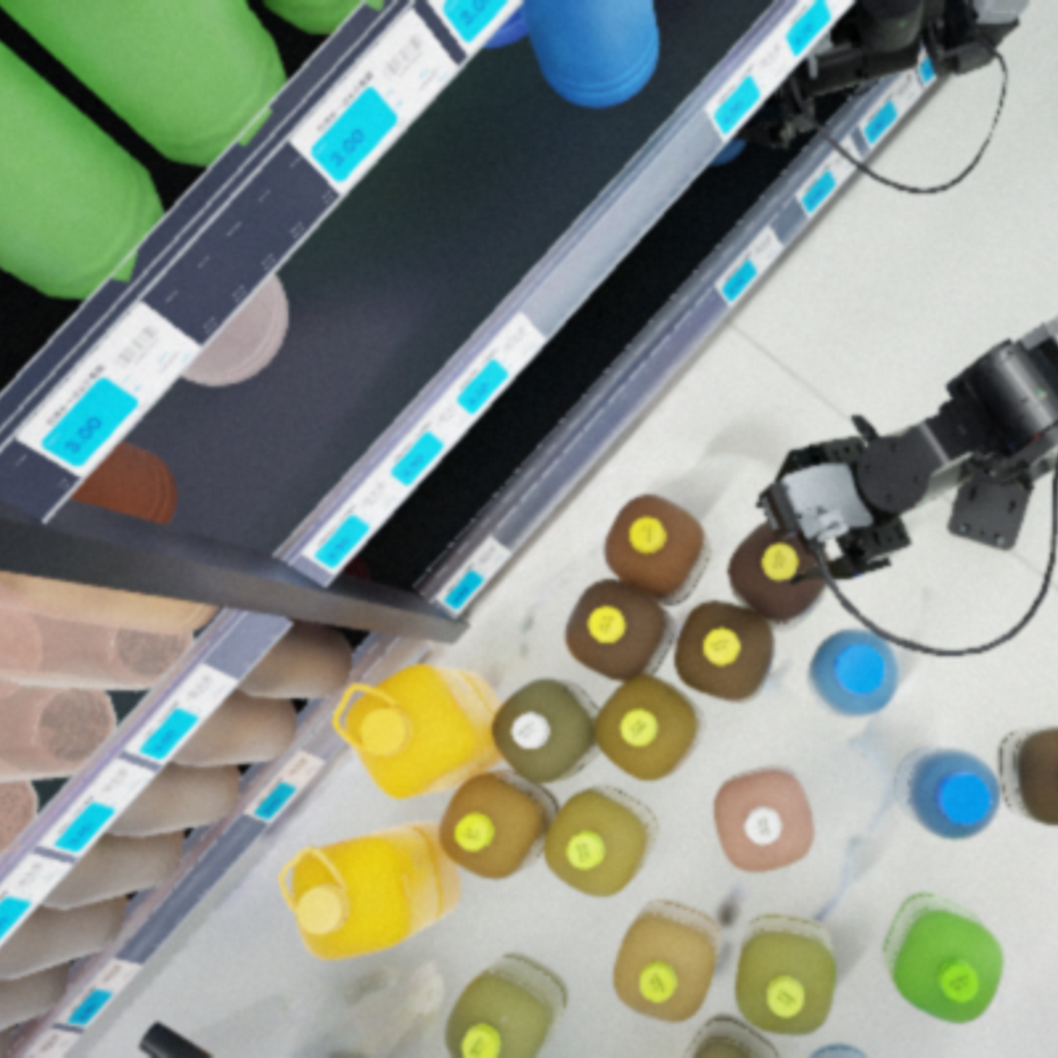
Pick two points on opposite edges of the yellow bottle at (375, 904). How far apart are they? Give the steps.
Actual size ≈ 9.9 cm
Opposite edges: (359, 836), (386, 949)
Apparent size = √((386 − 359)² + (949 − 836)²) = 116 px
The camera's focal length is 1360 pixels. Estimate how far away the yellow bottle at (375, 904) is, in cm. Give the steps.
Depth = focal length × actual size ÷ apparent size = 1360 × 9.9 ÷ 116 = 116.1 cm
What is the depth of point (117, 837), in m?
1.19
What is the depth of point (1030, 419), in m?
0.98
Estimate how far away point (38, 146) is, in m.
0.50
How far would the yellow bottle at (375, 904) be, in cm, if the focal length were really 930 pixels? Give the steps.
Depth = focal length × actual size ÷ apparent size = 930 × 9.9 ÷ 116 = 79.4 cm
